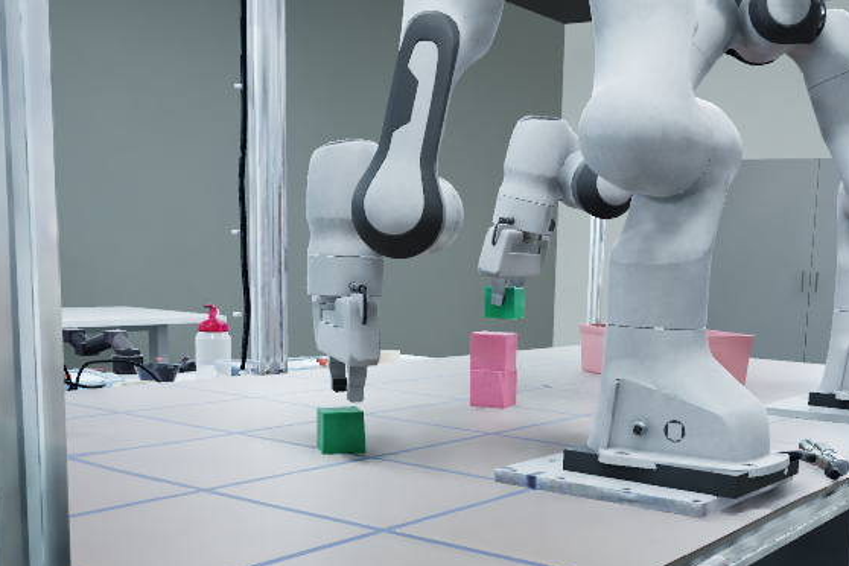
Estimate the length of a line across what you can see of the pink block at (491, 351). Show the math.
True span: about 7.8 cm
Endpoints: (470, 351), (517, 351)
Span in the image = 517 - 470 = 47 px
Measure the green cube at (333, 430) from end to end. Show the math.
True span: about 5.9 cm
Endpoints: (316, 431), (365, 429)
Span in the image = sqrt((365 - 316)^2 + (431 - 429)^2) = 49 px
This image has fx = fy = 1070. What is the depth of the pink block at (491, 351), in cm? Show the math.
Depth = focal length * true span / span in the image = 1070 * 7.8 / 47 = 177.6 cm
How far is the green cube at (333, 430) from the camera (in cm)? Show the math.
Depth = focal length * true span / span in the image = 1070 * 5.9 / 49 = 128.8 cm
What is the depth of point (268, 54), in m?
1.923
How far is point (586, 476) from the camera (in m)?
1.132
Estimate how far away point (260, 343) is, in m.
1.992
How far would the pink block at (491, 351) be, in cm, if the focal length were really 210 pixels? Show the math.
Depth = focal length * true span / span in the image = 210 * 7.8 / 47 = 34.9 cm
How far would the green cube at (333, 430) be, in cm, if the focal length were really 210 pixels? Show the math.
Depth = focal length * true span / span in the image = 210 * 5.9 / 49 = 25.3 cm
